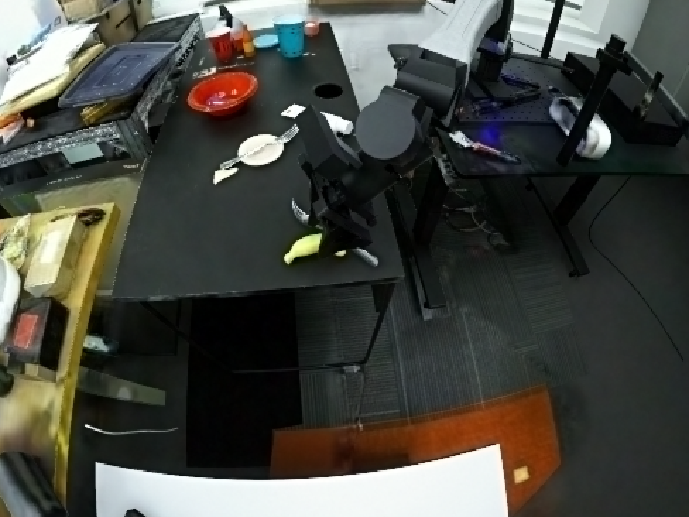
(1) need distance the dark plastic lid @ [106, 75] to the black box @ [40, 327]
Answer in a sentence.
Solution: The estimated distance from the black box @ [40, 327] to the dark plastic lid @ [106, 75] is 71.0 cm.
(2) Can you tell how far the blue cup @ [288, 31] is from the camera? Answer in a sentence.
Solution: From the look of it, the blue cup @ [288, 31] is 79.2 cm from the camera.
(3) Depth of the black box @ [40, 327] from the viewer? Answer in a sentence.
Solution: The range from the camera to the black box @ [40, 327] is 37.3 cm.
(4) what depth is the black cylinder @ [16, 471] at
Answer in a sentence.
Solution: The camera is separated from the black cylinder @ [16, 471] by 24.0 cm.
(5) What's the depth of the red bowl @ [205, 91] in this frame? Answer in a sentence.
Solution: In camera coordinates, the red bowl @ [205, 91] has a depth of 73.9 cm.
